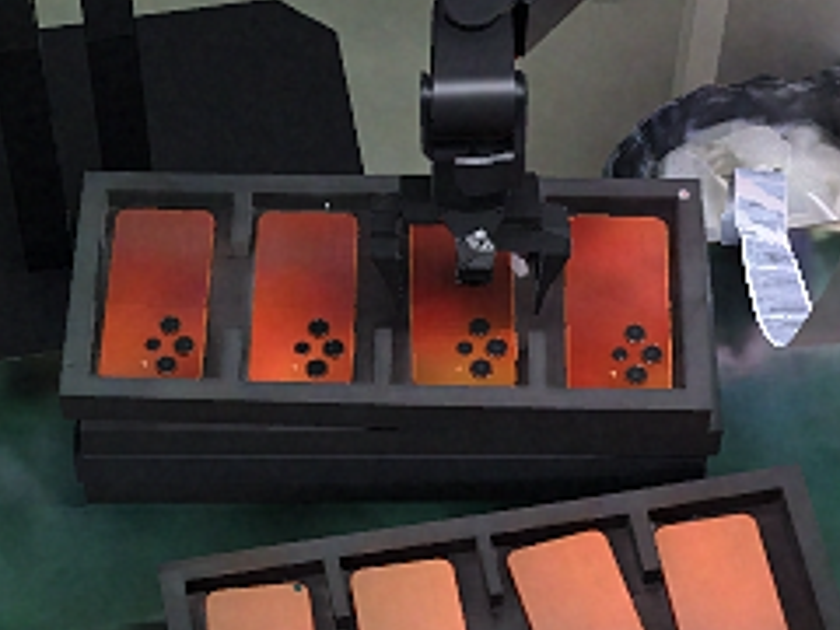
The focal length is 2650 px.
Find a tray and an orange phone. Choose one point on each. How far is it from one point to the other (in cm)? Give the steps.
Tray: pixel (159, 463), depth ~ 203.8 cm
Orange phone: pixel (306, 330), depth ~ 202.0 cm
Difference across the image ~ 15.1 cm
Depth difference = 203.8 - 202.0 = 1.8 cm
Total distance = sqrt(difference across the image**2 + depth difference**2) = sqrt(15.1**2 + 1.8**2) = 15.2 cm
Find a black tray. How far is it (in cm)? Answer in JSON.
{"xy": [806, 575], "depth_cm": 194.1}
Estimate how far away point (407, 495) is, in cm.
206.6
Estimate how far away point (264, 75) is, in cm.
295.1
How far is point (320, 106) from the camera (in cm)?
292.1
